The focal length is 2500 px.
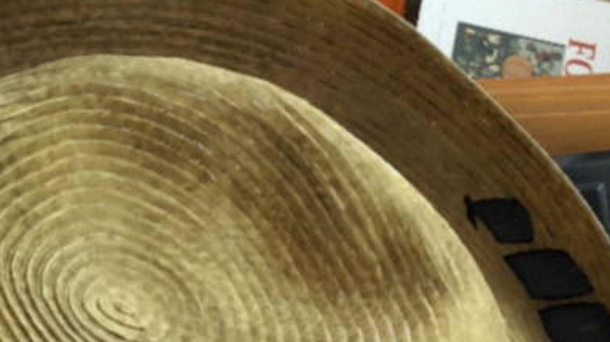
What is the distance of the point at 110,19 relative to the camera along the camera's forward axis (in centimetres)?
78.0

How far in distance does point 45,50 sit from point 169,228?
118 mm

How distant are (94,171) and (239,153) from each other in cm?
4.2

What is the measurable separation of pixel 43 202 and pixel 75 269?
20 millimetres

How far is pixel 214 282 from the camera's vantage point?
0.67m

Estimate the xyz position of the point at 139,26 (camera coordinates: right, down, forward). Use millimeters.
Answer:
(-51, -45, 780)

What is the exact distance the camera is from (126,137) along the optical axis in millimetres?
680

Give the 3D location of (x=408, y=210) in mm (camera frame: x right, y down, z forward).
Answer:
(28, 11, 688)

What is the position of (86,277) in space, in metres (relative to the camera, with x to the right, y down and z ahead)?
(-0.057, 0.028, 0.658)

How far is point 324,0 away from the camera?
2.538 feet

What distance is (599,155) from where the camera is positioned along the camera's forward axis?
2.608 feet

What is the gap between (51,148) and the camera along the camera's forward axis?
2.179 ft

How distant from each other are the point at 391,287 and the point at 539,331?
0.10 metres

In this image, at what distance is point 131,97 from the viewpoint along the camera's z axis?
68.0 centimetres

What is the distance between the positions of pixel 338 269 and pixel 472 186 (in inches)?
4.09

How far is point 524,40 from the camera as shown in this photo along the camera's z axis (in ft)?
4.01

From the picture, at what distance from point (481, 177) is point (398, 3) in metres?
0.46

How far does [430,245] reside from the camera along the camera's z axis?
0.69m
